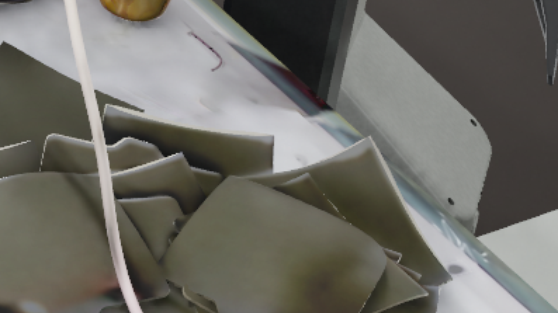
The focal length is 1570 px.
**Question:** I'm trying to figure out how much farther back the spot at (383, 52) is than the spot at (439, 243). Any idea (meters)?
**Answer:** 0.781

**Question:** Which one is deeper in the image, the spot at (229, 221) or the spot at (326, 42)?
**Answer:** spot at (326, 42)

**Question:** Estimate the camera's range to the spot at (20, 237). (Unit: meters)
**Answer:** 0.996

